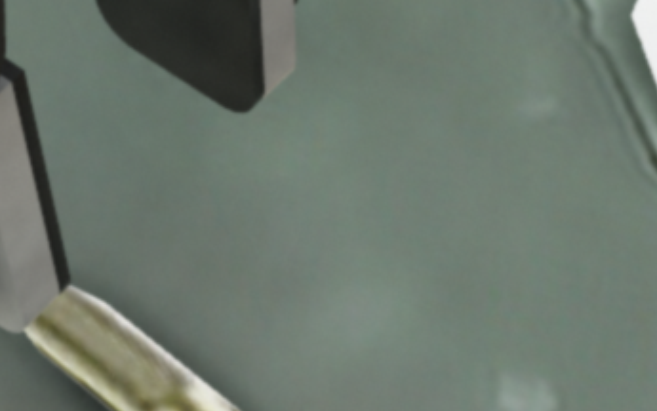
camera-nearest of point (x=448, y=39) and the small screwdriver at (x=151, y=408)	The small screwdriver at (x=151, y=408)
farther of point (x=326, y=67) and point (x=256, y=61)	Point (x=326, y=67)
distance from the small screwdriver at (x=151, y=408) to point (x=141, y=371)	5 millimetres
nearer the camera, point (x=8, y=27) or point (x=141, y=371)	Point (x=141, y=371)
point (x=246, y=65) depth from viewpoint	248 millimetres
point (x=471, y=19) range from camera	327 millimetres
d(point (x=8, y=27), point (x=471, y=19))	61 millimetres
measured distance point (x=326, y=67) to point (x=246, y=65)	76 millimetres
